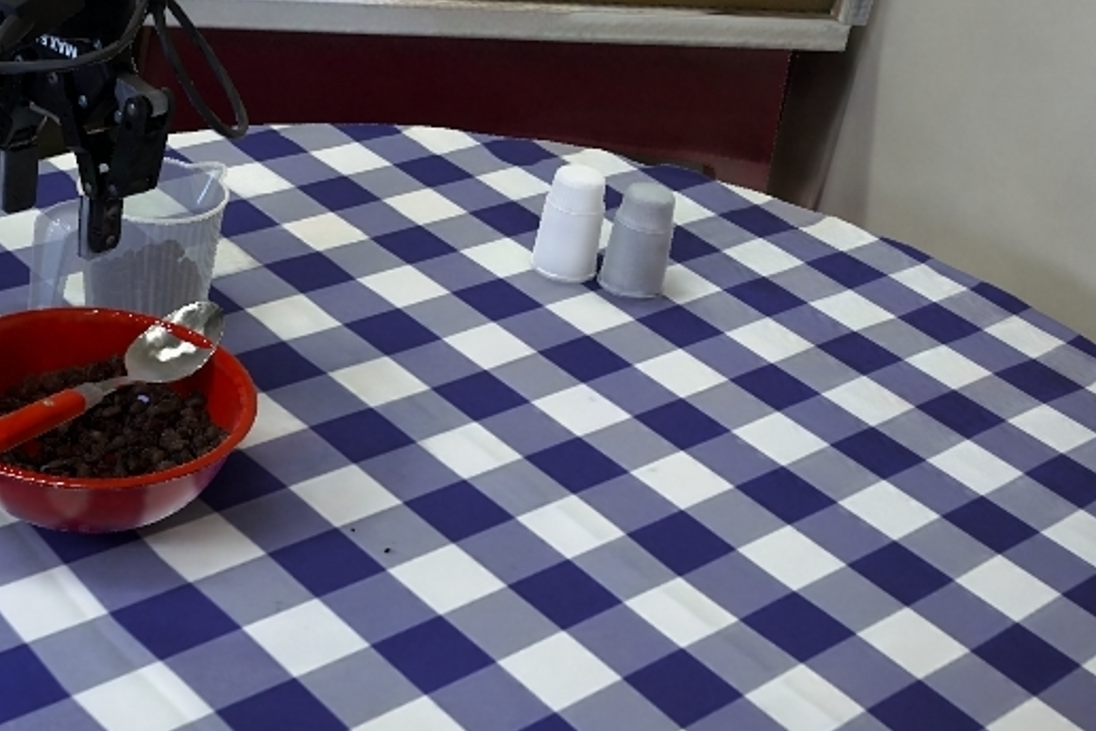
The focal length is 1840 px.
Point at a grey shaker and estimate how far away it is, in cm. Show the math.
Location: (644, 207)
Edge pixels: (625, 299), (659, 185)
Apparent size = sqrt((659 - 625)^2 + (299 - 185)^2) = 119 px
True size ≈ 7.7 cm
Depth = focal length * true size / apparent size = 1840 * 7.7 / 119 = 119.1 cm
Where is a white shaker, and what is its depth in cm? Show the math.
Location: (572, 239)
Edge pixels: (559, 280), (587, 165)
Apparent size = sqrt((587 - 559)^2 + (280 - 165)^2) = 118 px
True size ≈ 7.6 cm
Depth = focal length * true size / apparent size = 1840 * 7.6 / 118 = 118.5 cm
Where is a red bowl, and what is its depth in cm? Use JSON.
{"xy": [122, 508], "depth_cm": 86.0}
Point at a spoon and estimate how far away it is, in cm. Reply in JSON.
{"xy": [158, 364], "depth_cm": 94.9}
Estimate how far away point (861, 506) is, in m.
1.03
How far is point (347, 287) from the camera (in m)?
1.15
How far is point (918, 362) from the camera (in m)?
1.19
